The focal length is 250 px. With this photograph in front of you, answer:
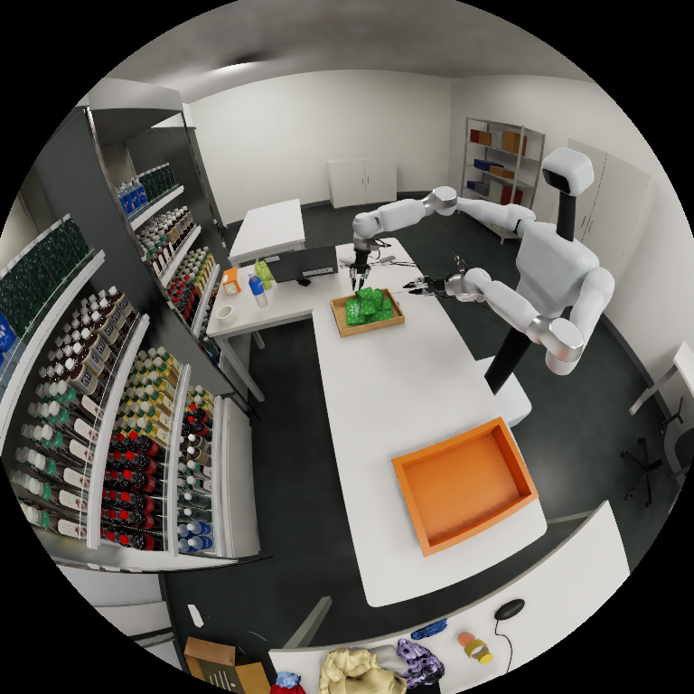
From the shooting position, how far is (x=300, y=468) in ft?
4.559

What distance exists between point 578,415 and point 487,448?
1541mm

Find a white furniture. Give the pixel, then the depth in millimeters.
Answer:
(275, 220), 2031 millimeters

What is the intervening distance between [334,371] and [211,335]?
691mm

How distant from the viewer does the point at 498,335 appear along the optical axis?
191.0 cm

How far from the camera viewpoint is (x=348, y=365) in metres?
0.938

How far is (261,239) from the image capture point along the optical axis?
5.822ft

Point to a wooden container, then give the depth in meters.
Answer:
[346, 330], 1.002 meters

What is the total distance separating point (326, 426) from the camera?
1560mm

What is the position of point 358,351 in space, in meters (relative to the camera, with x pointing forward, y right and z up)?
(0.975, 0.044, -0.019)

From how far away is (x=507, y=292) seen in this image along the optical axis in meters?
0.581

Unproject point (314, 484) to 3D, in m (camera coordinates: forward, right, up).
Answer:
(1.319, -0.189, -0.814)

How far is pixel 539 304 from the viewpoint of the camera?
751 millimetres

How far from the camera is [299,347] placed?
201.7 cm

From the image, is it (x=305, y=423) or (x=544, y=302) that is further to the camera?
(x=305, y=423)

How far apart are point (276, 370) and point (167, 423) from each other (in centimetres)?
111.4

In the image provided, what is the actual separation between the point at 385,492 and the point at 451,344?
62.0 cm

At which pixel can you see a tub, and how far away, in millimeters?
(437, 490), 614 millimeters

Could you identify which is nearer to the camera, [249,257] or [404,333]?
[404,333]

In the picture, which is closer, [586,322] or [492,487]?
[586,322]
